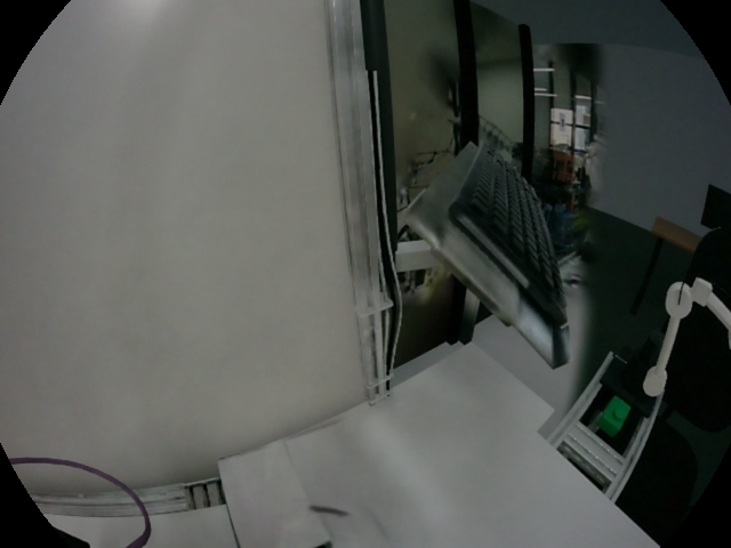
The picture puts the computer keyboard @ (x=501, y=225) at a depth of 21.4 cm.
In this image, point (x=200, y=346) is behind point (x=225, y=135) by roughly 6.8 cm.
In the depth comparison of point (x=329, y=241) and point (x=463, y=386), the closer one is point (x=329, y=241).
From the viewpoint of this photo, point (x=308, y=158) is 25.9 cm away.
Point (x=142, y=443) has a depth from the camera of 26.6 cm.
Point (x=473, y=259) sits 20.1 cm from the camera.
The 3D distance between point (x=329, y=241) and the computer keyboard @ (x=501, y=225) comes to 18.4 cm.
